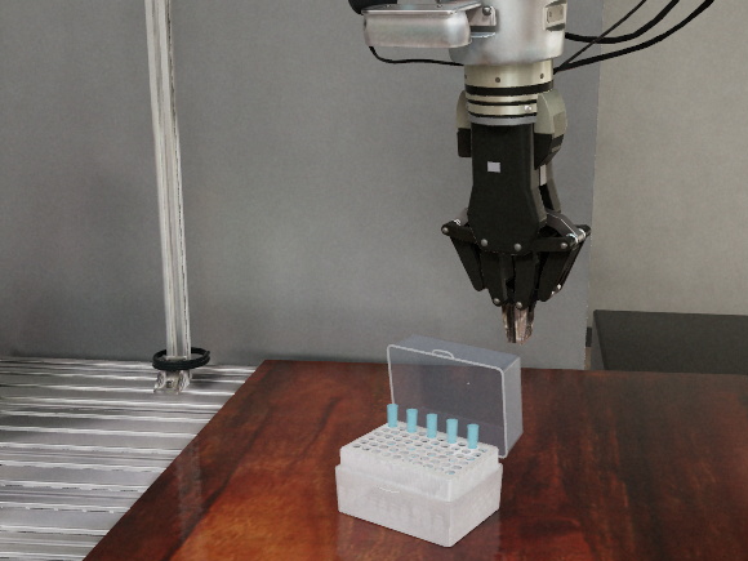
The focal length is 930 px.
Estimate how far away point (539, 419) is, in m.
1.017
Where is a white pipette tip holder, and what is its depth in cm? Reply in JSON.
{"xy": [427, 498], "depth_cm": 74.8}
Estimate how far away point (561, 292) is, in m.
1.161
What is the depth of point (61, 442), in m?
0.929
